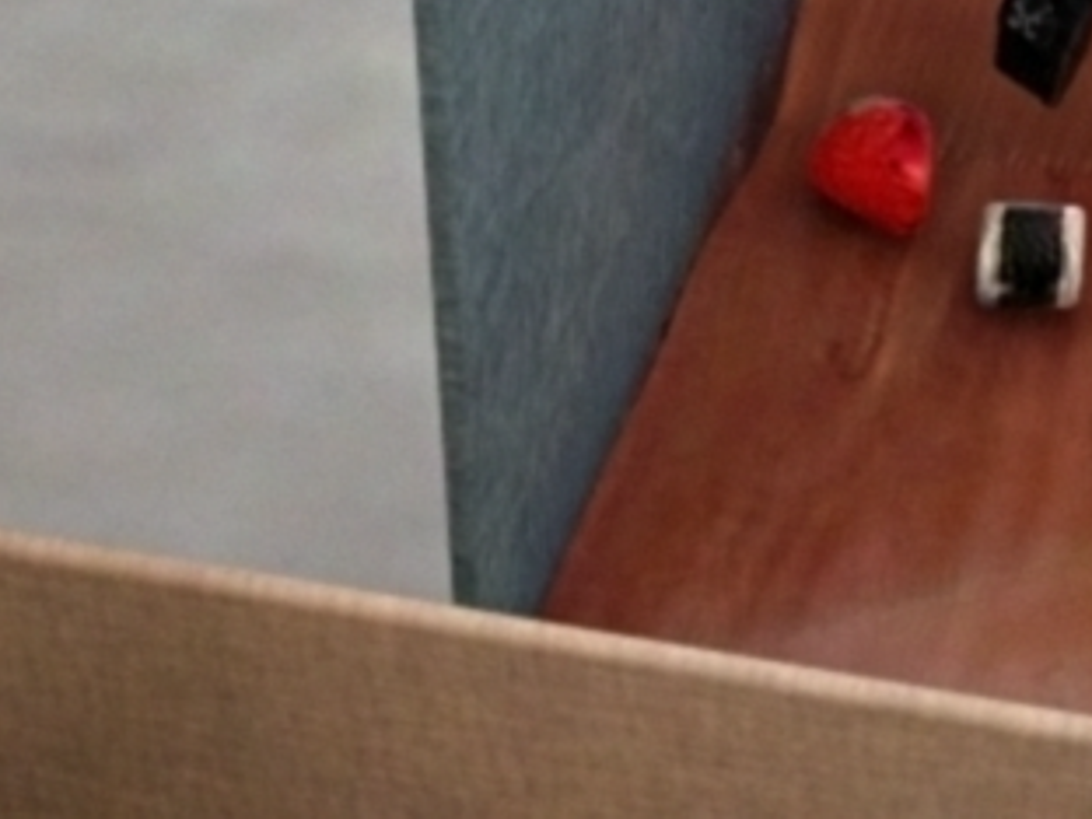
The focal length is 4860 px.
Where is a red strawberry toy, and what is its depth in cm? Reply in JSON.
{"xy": [880, 180], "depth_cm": 168.1}
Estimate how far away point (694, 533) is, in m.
1.578
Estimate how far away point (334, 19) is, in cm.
290.9
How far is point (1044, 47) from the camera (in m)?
1.548
